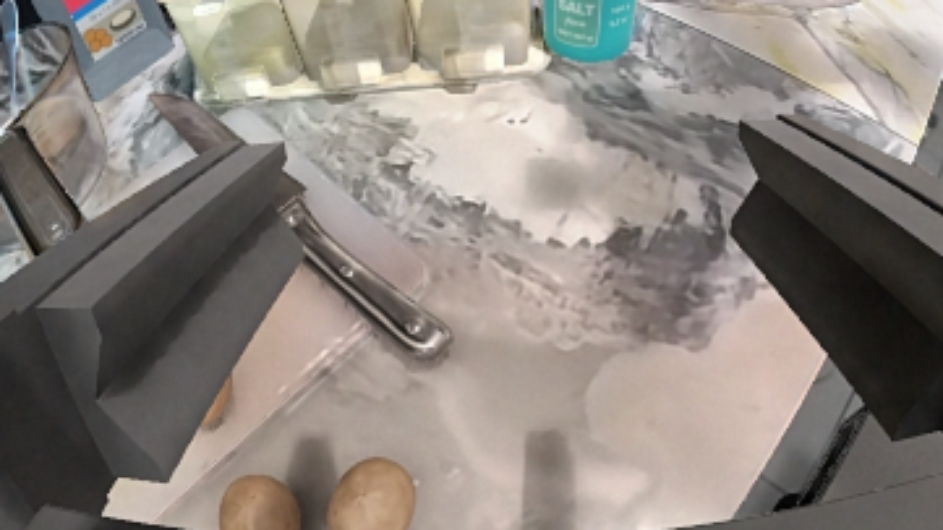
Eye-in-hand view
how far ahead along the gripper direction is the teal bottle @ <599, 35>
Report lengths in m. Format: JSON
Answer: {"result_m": 0.277}
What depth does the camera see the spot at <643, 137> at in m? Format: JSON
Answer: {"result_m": 0.342}
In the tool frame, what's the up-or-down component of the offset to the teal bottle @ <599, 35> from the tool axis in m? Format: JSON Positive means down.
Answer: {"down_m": -0.004}
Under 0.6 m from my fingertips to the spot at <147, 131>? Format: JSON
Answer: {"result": true}
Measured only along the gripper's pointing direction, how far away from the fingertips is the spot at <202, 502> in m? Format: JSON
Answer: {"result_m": 0.056}
